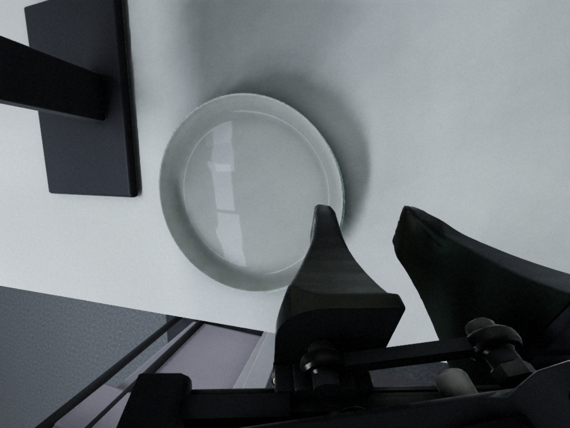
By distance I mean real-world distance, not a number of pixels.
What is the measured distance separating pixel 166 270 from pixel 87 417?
1.995ft

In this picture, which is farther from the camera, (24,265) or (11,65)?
(24,265)

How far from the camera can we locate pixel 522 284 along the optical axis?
0.062m

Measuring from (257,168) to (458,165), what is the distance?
0.171m

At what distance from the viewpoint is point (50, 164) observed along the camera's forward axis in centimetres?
33.1

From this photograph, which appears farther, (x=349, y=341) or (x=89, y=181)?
(x=89, y=181)

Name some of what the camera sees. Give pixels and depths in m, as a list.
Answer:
- grey plate (256, 157): 0.236 m
- monitor stand (87, 106): 0.271 m

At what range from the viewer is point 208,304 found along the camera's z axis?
29.9 centimetres

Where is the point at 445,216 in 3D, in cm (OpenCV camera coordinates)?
(13.5, 0.2, 20.9)

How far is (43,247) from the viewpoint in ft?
1.245

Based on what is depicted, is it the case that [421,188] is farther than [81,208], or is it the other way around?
[81,208]

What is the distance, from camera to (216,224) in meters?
0.264

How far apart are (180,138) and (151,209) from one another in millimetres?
111

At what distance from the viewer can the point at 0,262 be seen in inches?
16.53

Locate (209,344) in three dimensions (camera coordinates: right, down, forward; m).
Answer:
(-0.272, 0.465, 0.890)

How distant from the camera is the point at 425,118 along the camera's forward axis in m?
0.203

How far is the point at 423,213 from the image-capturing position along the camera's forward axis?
0.357 ft

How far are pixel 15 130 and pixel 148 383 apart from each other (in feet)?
1.635
